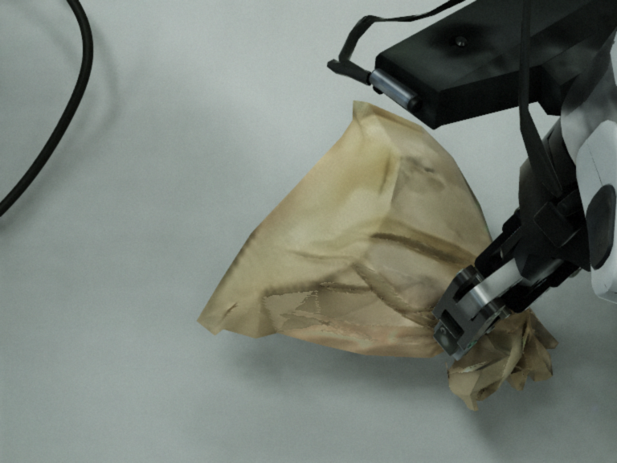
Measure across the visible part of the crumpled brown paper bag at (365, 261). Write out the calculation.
Physical size: about 12.9 cm
Edge pixels: (314, 343), (441, 145)
Size in pixels = sqrt((441 - 314)^2 + (343 - 145)^2) = 235 px
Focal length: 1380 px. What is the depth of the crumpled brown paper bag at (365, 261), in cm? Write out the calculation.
Distance from the camera = focal length * physical size / size in pixels = 1380 * 12.9 / 235 = 75.8 cm
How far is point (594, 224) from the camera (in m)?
0.556
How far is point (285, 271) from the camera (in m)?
0.723
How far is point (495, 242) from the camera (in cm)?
66.5
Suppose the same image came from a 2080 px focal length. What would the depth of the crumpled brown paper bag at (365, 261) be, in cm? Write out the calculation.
Distance from the camera = focal length * physical size / size in pixels = 2080 * 12.9 / 235 = 114.2 cm
